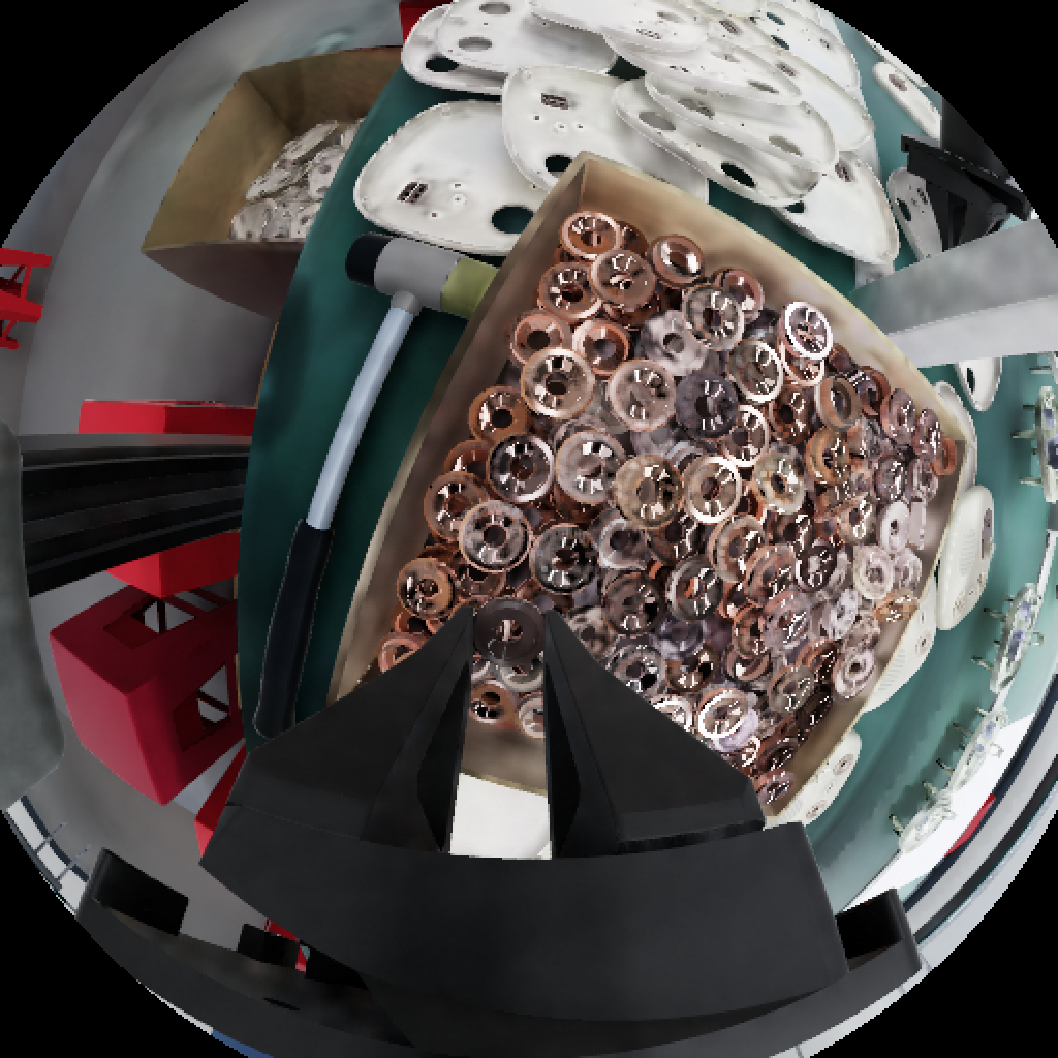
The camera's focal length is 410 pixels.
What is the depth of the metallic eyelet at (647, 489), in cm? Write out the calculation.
True span ≈ 2.0 cm
Endpoints: (647, 454), (647, 528)
Span in the image = 528 - 454 = 74 px
Depth = focal length * true span / span in the image = 410 * 2.0 / 74 = 11.1 cm
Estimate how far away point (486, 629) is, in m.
0.109
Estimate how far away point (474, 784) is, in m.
0.142
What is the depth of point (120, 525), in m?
0.221
